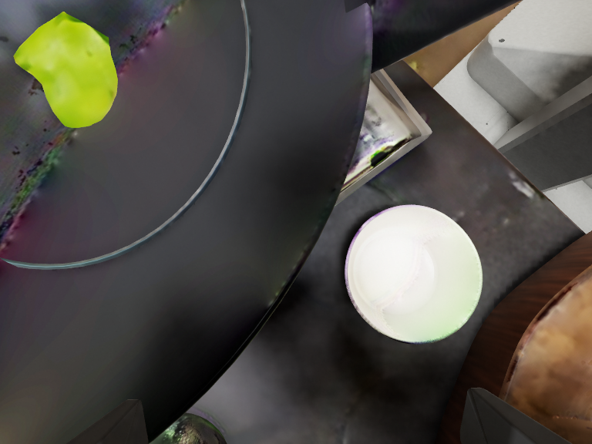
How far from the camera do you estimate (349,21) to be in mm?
158

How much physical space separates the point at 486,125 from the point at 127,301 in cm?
91.0

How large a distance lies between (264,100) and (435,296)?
25.1 cm

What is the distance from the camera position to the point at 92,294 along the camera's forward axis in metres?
0.207

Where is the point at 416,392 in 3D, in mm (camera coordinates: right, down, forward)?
(111, 157, 360)

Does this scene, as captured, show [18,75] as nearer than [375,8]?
No

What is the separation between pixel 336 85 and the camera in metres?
0.158

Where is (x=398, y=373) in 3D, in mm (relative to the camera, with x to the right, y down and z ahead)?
(94, 140, 362)

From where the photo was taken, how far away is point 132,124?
246 mm

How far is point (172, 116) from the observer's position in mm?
238

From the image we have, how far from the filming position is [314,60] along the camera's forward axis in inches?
6.89

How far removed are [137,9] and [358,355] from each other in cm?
32.3

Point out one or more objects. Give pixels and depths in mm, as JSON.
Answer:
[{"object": "small white bowl", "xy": [408, 257], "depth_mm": 370}, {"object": "lettuce leaf", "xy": [62, 65], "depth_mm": 245}]

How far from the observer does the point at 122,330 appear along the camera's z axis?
0.181m

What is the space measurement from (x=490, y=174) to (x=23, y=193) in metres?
0.385

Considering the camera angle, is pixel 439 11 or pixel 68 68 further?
pixel 68 68

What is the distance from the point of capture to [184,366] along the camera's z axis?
0.139 metres

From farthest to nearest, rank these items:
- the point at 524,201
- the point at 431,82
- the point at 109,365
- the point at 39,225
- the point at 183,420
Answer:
the point at 431,82
the point at 524,201
the point at 183,420
the point at 39,225
the point at 109,365
